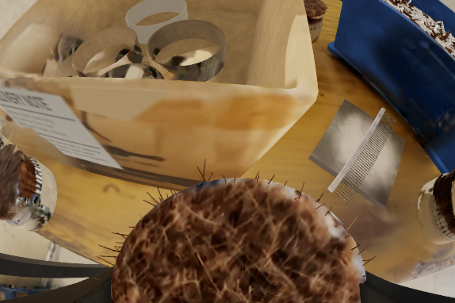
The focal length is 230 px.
**Question:** What is the separation between the fingertips and the plastic ring at [130, 37], in cm?
**Answer:** 27.8 cm.

**Question:** How big is the sideways gap from the hand to the grey metal plate at [346, 120], and which way, in cm?
**Answer:** Right: 14.0 cm.

**Question:** Which direction, up or down in its own view, must the hand go to point right at the grey metal plate at [346, 120]?
**Answer:** Up.

**Question:** How much more forward travel do the fingers need to be level with the grey metal plate at [346, 120], in cm?
**Answer:** 18.5 cm.

